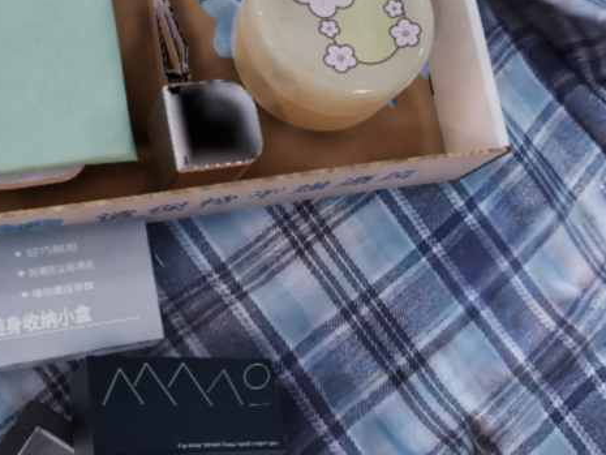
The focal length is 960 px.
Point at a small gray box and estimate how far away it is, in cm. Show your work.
Position in the image: (60, 275)
Endpoints: (45, 228), (67, 361)
Apparent span = √((67 − 45)² + (361 − 228)²) = 135 px
True span ≈ 4.6 cm
Distance = focal length × true span ÷ apparent span = 960 × 4.6 ÷ 135 = 32.7 cm
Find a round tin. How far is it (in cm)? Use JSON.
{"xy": [240, 51], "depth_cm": 37.6}
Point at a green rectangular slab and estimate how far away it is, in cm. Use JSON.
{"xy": [11, 110], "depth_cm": 33.8}
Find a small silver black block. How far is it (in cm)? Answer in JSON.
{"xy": [192, 155], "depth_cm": 33.1}
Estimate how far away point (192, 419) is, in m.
0.320
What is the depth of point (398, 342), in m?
0.383
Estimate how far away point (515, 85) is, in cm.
43.8
